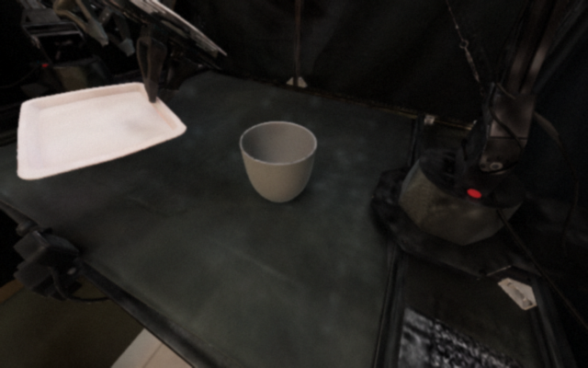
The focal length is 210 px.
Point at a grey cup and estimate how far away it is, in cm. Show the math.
Position in the image: (290, 145)
Edge pixels: (278, 121), (278, 202)
Size in the image = 202 − 121 = 81 px
Physical size ≈ 14.6 cm
Distance from the camera = focal length × physical size / size in the image = 210 × 14.6 / 81 = 37.9 cm
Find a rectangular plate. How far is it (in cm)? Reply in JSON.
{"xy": [58, 143], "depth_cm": 23.9}
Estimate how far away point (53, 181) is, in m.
0.410
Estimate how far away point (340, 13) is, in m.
0.618
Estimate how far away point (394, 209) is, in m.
0.331
